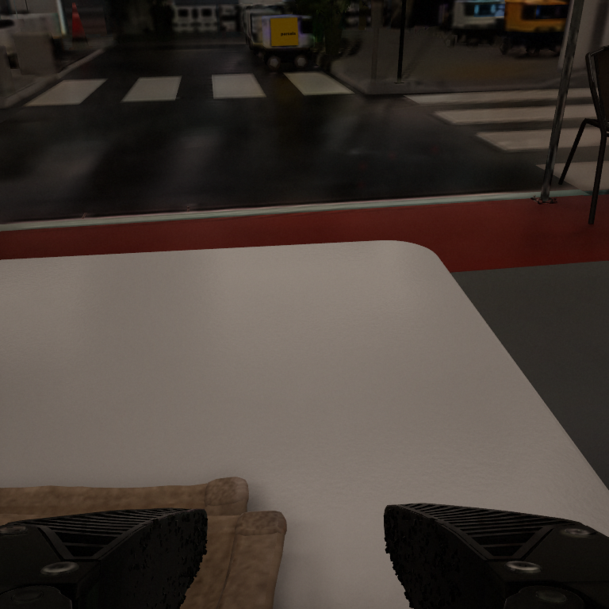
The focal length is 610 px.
Q1. Is the separation between the spot at pixel [281, 407] and the camera under 29 inches? Answer yes or no.
A1. yes

Q2. Tell me the distance from the viewpoint to the spot at pixel [32, 380]. I need it in inches.
A2. 13

Q3. Distance of the spot at pixel [309, 338] from camera < 8 inches? Answer yes or no.
A3. no

Q4. Give the 3D distance separating the spot at pixel [381, 561] and the spot at pixel [17, 283]. I need it in inches.
A4. 14

Q5. Estimate how far from the lens the spot at pixel [283, 584] is. I need it in inches.
A5. 9

Q6. I'd like the distance from the camera to the spot at pixel [229, 494]. I need it in inches.
A6. 10

Q7. I want to know how far the spot at pixel [17, 283] is from the camera. I need it in inches.
A7. 18

